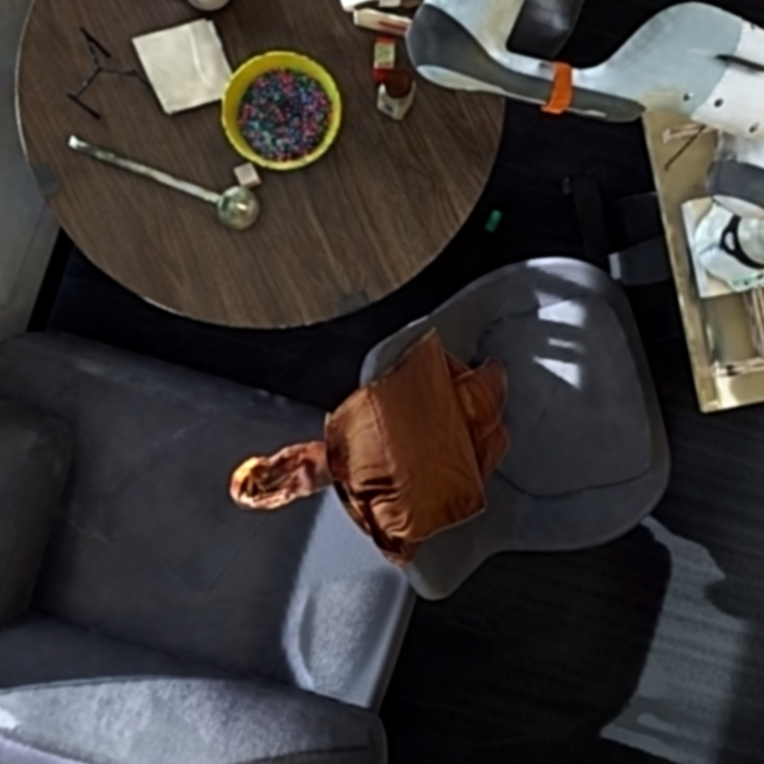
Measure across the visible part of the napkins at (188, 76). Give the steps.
Physical span ≈ 12.8 cm
Opposite edges: (173, 27), (197, 105)
Span in the image = √((197 − 173)² + (105 − 27)²) = 82 px
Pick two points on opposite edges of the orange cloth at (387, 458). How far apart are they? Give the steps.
Physical span ≈ 31.2 cm
Opposite edges: (346, 400), (439, 530)
Span in the image = √((439 − 346)² + (530 − 400)²) = 160 px
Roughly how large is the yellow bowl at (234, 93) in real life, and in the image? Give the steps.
Physical span ≈ 17.6 cm
Opposite edges: (221, 110), (340, 110)
Span in the image = 340 − 221 = 119 px
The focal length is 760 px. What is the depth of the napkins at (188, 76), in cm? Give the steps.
Distance = focal length × physical span ÷ span in the image = 760 × 12.8 ÷ 82 = 118.6 cm
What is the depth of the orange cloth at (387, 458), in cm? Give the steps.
Distance = focal length × physical span ÷ span in the image = 760 × 31.2 ÷ 160 = 148.2 cm
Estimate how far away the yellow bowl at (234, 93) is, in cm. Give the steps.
Distance = focal length × physical span ÷ span in the image = 760 × 17.6 ÷ 119 = 112.4 cm
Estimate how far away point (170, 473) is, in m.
1.789
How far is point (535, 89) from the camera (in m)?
0.779
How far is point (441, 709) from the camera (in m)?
2.165
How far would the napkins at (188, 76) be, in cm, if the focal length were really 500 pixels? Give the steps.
Distance = focal length × physical span ÷ span in the image = 500 × 12.8 ÷ 82 = 78.0 cm
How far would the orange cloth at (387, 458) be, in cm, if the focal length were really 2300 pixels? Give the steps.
Distance = focal length × physical span ÷ span in the image = 2300 × 31.2 ÷ 160 = 448.5 cm
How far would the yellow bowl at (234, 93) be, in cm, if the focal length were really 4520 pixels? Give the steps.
Distance = focal length × physical span ÷ span in the image = 4520 × 17.6 ÷ 119 = 668.5 cm
